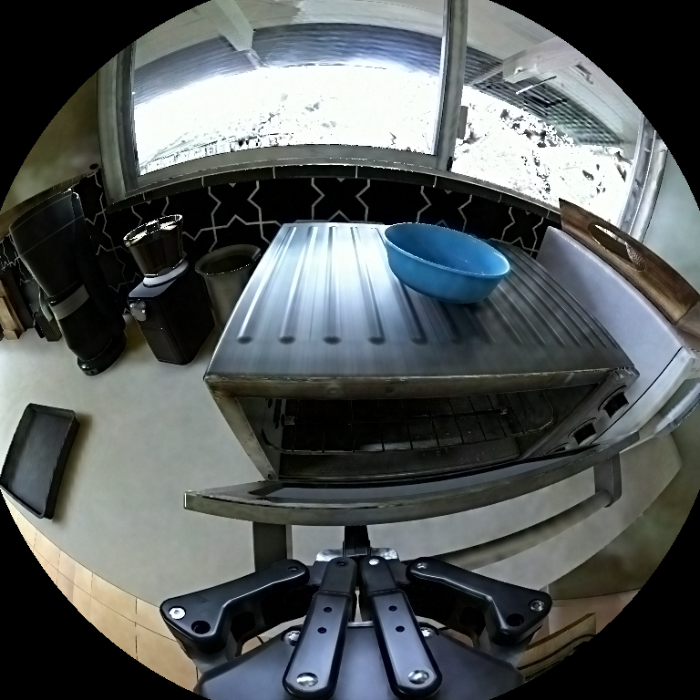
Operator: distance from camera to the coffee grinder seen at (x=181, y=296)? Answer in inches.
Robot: Looks like 16.1 inches.
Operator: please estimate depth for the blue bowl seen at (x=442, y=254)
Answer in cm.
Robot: It's roughly 25.4 centimetres from the lens.
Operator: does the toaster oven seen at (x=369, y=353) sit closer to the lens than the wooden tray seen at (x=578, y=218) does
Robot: yes
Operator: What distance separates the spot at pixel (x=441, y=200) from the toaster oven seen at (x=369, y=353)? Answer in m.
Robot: Close to 0.456 metres.
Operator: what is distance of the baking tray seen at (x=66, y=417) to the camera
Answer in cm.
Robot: About 31.2 centimetres from the camera.
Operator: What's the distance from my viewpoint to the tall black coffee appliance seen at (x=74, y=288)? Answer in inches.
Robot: Somewhere near 12.3 inches.
